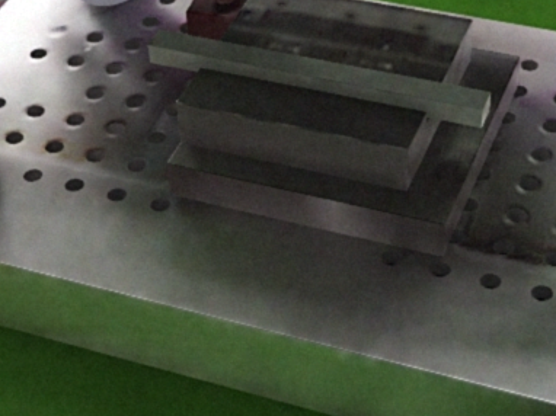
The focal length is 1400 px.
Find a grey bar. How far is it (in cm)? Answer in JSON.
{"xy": [360, 83], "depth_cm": 70.8}
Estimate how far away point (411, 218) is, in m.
0.68
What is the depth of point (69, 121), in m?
0.79
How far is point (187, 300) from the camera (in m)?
0.68
